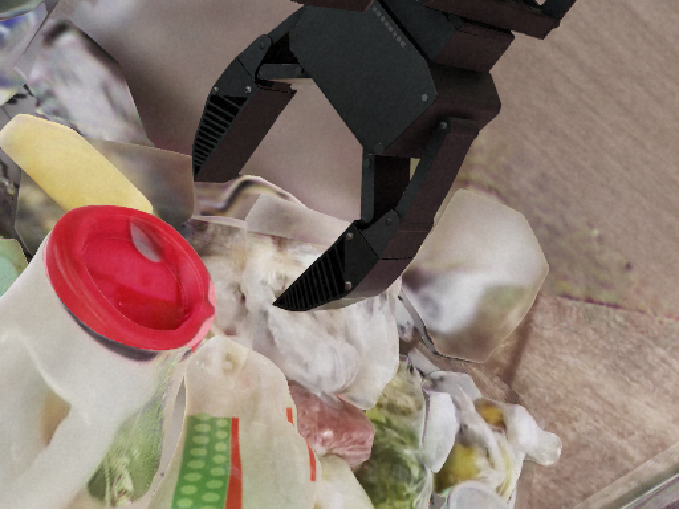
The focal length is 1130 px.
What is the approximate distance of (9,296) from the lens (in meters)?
0.571

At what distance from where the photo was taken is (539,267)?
1133mm

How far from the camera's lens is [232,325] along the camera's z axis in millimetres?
884

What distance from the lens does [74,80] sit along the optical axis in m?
1.081

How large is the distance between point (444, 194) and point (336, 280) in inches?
2.44

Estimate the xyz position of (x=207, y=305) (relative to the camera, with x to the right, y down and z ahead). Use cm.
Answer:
(-6.8, 2.6, 58.2)

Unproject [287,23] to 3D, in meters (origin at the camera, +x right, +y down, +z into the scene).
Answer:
(-0.024, -0.108, 0.526)

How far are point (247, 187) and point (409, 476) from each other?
0.363m

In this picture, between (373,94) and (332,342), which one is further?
(332,342)

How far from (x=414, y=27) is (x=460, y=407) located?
2.086ft

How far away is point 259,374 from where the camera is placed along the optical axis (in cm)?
67.1

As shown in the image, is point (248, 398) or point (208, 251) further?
point (208, 251)

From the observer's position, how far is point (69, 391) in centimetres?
54.8

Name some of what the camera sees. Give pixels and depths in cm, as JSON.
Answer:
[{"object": "translucent plastic bag", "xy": [500, 273], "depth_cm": 109.5}]

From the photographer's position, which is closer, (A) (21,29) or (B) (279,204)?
(A) (21,29)

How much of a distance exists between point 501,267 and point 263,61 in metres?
0.604

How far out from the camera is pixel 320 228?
3.371 ft

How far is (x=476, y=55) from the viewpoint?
481 millimetres
